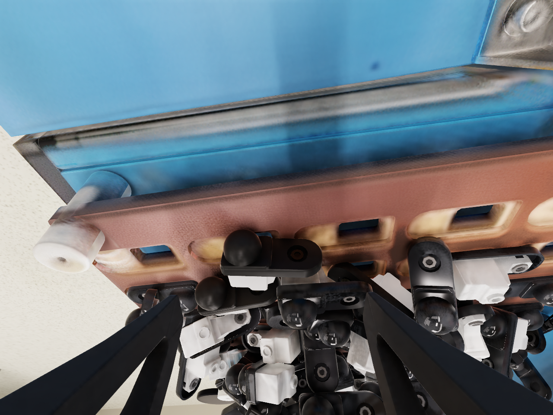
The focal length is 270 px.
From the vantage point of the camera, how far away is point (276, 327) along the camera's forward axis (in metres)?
0.177

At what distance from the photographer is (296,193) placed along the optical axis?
131 millimetres

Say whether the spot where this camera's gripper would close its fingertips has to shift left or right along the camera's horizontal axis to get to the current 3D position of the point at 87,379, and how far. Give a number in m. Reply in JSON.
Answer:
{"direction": "left", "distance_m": 0.038}

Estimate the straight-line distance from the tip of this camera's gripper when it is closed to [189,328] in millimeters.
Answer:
93

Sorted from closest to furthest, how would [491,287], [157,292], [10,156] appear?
[491,287] → [157,292] → [10,156]

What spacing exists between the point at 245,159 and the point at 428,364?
13.4 cm

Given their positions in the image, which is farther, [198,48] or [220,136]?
[220,136]

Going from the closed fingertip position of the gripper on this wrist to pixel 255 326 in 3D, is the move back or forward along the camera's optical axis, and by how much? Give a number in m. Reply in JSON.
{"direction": "forward", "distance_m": 0.081}

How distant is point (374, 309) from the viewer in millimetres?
96

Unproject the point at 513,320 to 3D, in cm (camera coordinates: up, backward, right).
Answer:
(-7.8, -19.0, 16.5)

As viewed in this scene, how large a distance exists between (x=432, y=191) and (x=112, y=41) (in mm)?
163

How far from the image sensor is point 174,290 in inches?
7.14

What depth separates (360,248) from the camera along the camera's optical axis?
0.162 metres

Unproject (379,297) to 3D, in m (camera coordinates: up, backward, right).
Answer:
(-0.032, -0.097, 0.037)

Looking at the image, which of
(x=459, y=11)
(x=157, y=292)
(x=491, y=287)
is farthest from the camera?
(x=157, y=292)

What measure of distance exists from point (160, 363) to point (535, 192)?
0.180m

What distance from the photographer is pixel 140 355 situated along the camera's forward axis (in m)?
0.077

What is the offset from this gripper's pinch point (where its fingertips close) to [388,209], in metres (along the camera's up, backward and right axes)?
(0.038, -0.032, 0.059)

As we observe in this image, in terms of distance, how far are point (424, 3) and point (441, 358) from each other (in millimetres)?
133

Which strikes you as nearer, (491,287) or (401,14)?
(401,14)

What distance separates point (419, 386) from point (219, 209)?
0.169 m

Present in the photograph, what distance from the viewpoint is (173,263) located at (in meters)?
0.174

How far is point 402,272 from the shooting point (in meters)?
0.185

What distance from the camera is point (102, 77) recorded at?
0.133 meters

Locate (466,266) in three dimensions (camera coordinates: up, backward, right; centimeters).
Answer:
(-3.5, -16.0, 11.1)

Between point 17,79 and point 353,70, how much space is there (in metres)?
0.164

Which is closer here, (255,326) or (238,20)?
(238,20)
